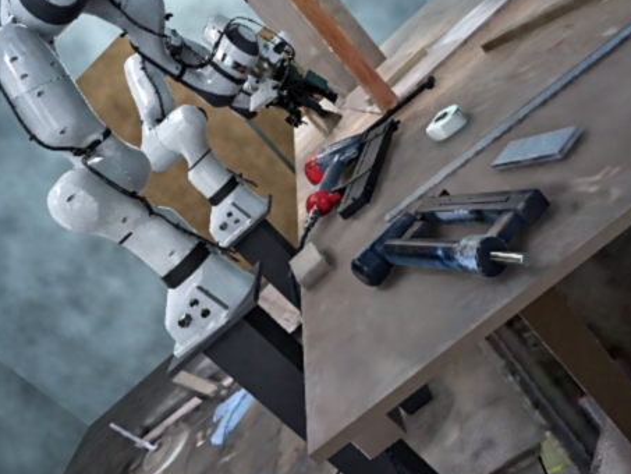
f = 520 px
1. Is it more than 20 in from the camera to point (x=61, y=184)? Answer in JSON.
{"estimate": true}
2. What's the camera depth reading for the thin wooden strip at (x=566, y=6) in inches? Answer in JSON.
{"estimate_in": 35.9}
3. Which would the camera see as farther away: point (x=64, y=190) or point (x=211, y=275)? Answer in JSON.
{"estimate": "point (x=211, y=275)"}
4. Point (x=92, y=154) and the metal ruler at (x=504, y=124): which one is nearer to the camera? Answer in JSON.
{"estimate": "metal ruler at (x=504, y=124)"}
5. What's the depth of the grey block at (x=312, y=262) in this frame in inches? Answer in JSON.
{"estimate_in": 32.4}
